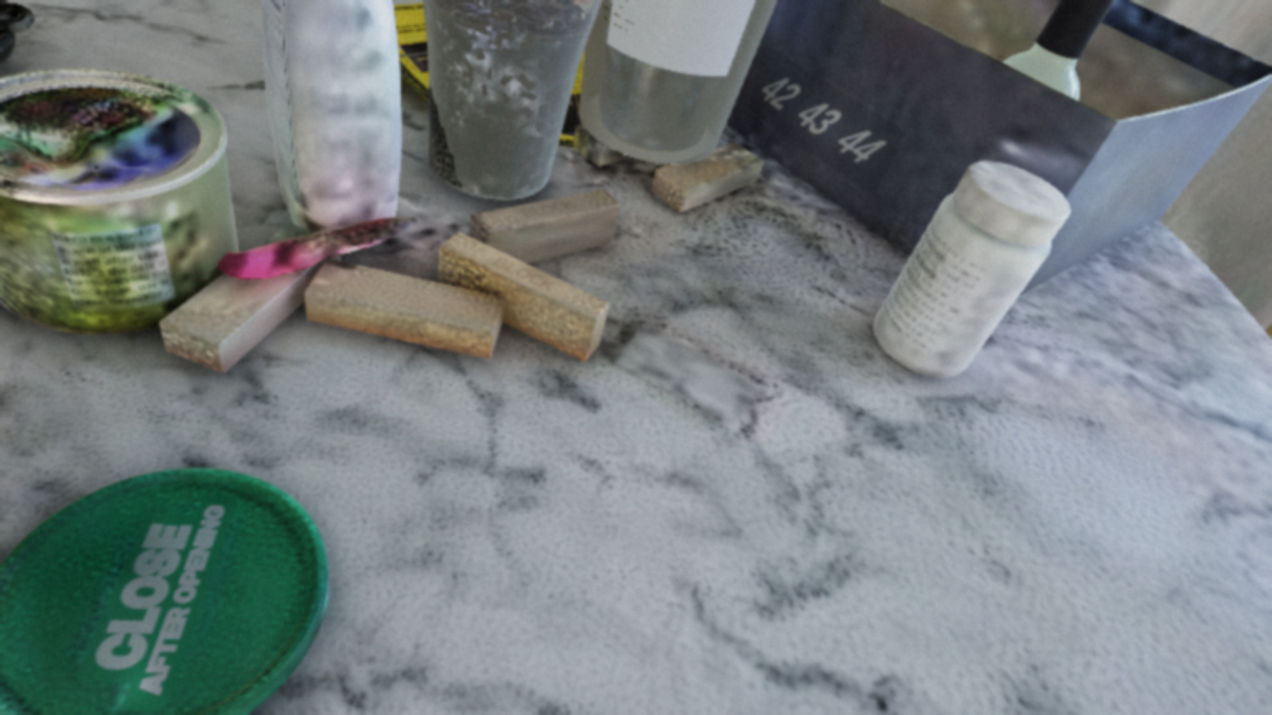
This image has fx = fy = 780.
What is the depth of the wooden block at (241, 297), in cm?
30.6
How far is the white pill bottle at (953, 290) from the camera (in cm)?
35.1
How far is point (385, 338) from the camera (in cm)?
31.9
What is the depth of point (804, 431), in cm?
33.4
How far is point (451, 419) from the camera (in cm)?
29.6
